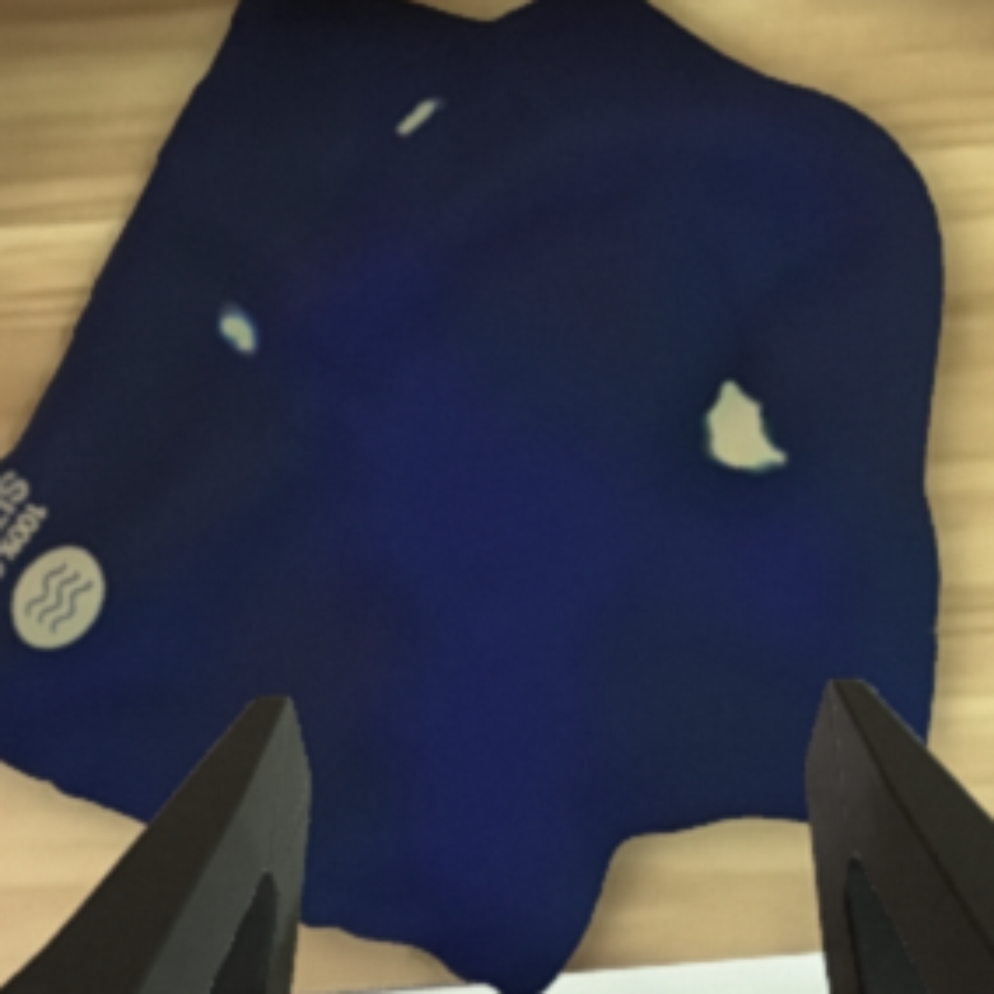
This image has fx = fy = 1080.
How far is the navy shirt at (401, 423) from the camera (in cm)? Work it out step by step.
True size: about 27.4 cm
Edge pixels: (102, 268), (934, 701)
Apparent size = sqrt((934 - 102)^2 + (701 - 268)^2) = 938 px
Distance = focal length * true size / apparent size = 1080 * 27.4 / 938 = 31.5 cm
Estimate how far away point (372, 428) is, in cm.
31.6
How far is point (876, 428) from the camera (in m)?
0.313
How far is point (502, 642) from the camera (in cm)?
30.3
